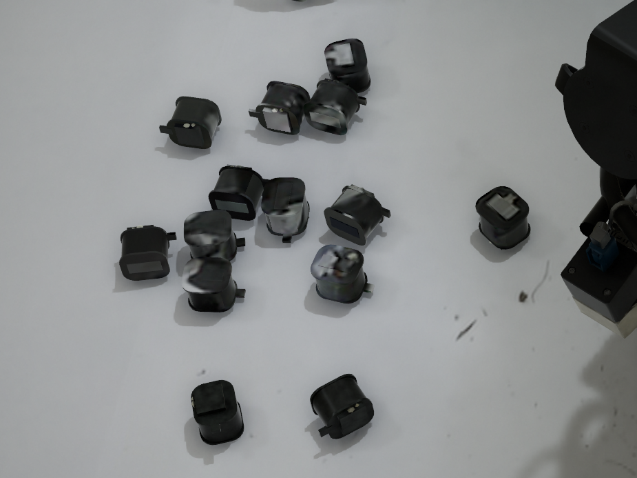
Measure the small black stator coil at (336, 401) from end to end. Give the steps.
True size ≈ 3.0 cm
Edge pixels: (327, 383), (352, 431)
Size in pixels = √((352 − 327)² + (431 − 383)²) = 54 px
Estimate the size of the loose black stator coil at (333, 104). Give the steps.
True size ≈ 3.5 cm
Edge pixels: (317, 128), (348, 84)
Size in pixels = √((348 − 317)² + (128 − 84)²) = 54 px
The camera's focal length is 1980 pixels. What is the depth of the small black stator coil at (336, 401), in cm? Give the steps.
Depth = focal length × true size ÷ size in pixels = 1980 × 3.0 ÷ 54 = 110.0 cm
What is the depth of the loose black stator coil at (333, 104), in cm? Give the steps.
Depth = focal length × true size ÷ size in pixels = 1980 × 3.5 ÷ 54 = 128.3 cm
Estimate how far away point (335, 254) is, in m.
1.139
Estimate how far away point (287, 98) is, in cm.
121.5
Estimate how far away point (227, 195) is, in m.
1.179
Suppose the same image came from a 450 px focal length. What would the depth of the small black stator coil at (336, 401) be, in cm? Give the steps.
Depth = focal length × true size ÷ size in pixels = 450 × 3.0 ÷ 54 = 25.0 cm
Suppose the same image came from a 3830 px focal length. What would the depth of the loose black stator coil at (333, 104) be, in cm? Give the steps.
Depth = focal length × true size ÷ size in pixels = 3830 × 3.5 ÷ 54 = 248.2 cm
